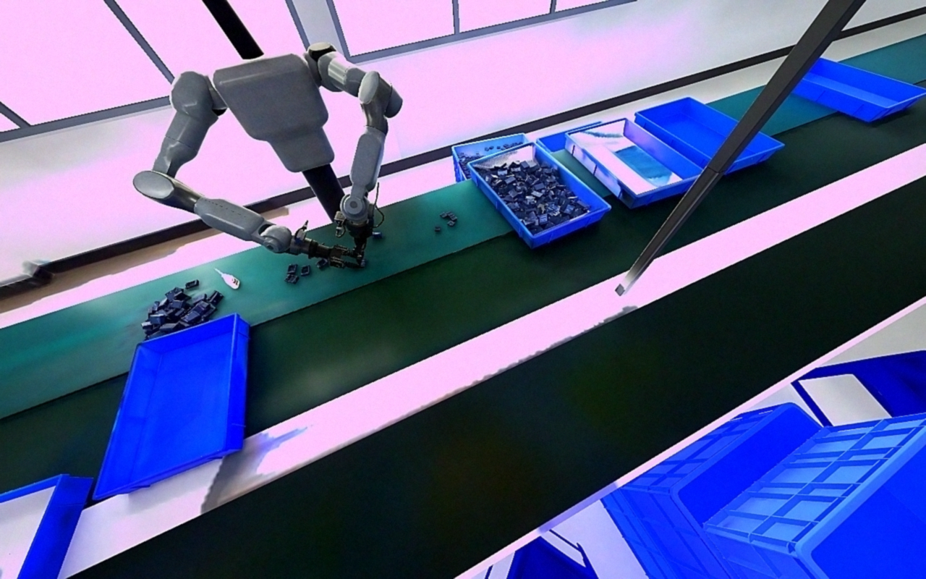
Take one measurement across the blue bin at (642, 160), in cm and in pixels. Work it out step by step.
Actual span ≈ 60.0 cm
Edge pixels: (578, 129), (675, 194)
Span in pixels = √((675 - 578)² + (194 - 129)²) = 117 px
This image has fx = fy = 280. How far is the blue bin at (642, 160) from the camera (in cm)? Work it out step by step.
Distance = focal length × actual span / span in pixels = 280 × 60.0 / 117 = 143.6 cm
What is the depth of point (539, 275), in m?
1.09
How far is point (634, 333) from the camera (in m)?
0.93
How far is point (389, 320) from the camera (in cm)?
102.0
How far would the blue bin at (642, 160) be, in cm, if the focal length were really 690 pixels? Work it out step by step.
Distance = focal length × actual span / span in pixels = 690 × 60.0 / 117 = 353.8 cm
